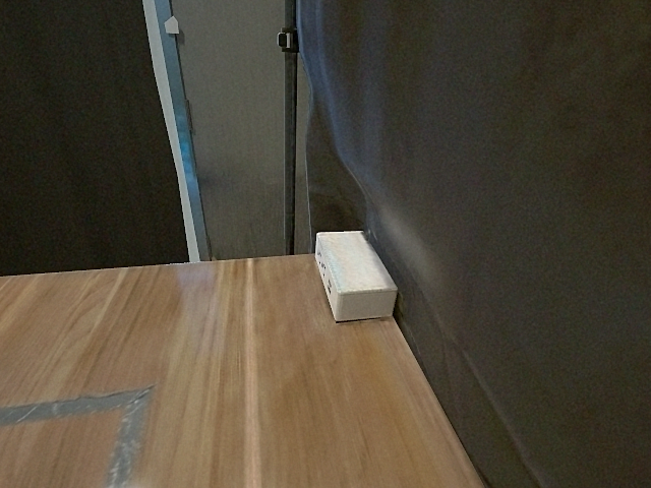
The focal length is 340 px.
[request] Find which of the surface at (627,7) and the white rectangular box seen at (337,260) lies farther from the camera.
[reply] white rectangular box seen at (337,260)
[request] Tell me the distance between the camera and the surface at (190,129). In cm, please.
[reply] 148.7
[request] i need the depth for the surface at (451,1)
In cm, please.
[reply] 21.2
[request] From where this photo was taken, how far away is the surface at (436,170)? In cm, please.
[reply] 26.1
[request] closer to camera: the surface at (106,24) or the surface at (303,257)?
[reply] surface at (303,257)
